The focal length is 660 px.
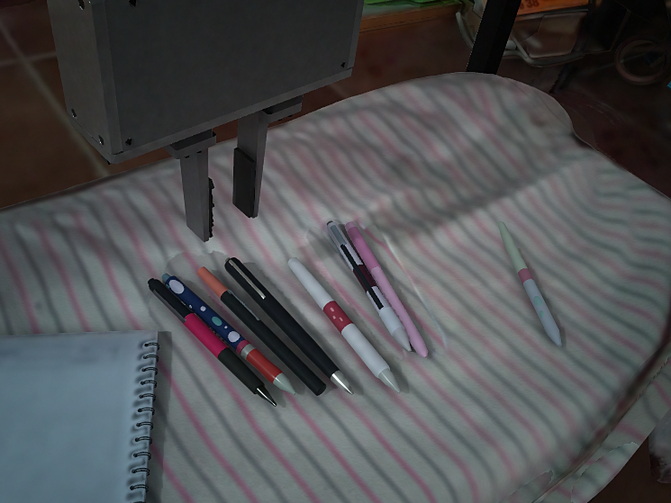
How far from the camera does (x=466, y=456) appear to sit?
415mm

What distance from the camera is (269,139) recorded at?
0.625 m

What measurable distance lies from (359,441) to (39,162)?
1.076m

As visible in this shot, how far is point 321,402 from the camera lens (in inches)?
16.91

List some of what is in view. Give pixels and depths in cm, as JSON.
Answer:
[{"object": "pale pen", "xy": [538, 304], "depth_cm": 50.6}, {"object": "black pen", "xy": [317, 387], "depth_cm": 42.7}, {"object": "white pen", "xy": [322, 298], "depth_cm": 48.0}, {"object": "navy pen", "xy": [262, 363], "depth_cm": 43.4}]

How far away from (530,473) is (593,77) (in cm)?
161.8

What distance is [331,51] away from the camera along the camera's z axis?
38.4 centimetres

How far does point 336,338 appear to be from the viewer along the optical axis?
18.47 inches

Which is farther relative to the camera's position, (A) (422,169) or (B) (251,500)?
(A) (422,169)

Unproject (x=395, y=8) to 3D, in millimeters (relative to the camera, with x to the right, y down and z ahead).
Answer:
(179, -720, 1952)

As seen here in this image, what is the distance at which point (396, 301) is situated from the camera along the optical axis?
1.603 ft

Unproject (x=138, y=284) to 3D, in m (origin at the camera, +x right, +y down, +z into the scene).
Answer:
(-0.144, 0.024, 0.483)

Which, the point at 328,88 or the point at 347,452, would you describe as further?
the point at 328,88

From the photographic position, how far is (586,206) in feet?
1.969

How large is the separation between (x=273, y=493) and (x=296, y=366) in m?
0.084

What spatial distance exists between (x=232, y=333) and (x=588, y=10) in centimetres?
172.3

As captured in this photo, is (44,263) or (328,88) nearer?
(44,263)

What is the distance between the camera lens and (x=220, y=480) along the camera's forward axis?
385 millimetres
